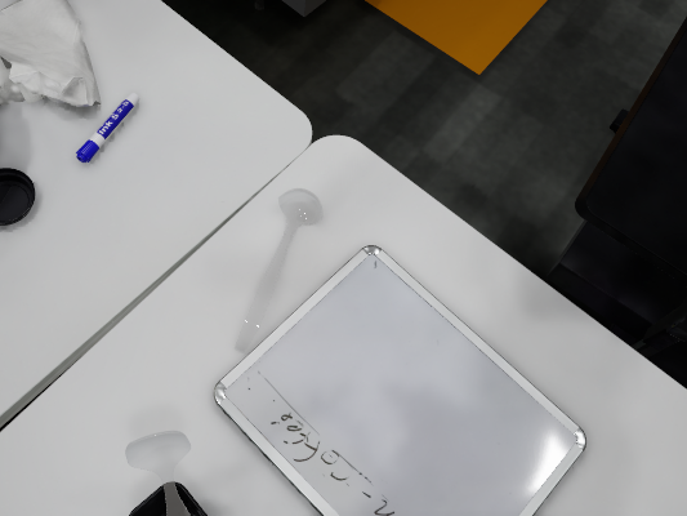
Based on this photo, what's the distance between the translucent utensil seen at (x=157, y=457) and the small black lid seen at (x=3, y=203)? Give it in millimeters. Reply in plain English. Close to 435 mm.
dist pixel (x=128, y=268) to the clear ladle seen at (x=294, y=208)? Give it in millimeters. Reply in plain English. Looks like 225 mm.
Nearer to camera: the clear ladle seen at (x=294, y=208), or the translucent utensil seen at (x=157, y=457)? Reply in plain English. Looks like the translucent utensil.
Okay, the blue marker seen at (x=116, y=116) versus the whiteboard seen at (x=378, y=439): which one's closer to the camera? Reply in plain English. The whiteboard is the nearer one.
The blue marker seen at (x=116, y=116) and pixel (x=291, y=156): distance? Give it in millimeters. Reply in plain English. Best guess: 244 mm.
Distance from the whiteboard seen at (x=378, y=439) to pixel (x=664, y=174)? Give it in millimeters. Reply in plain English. Around 496 mm.
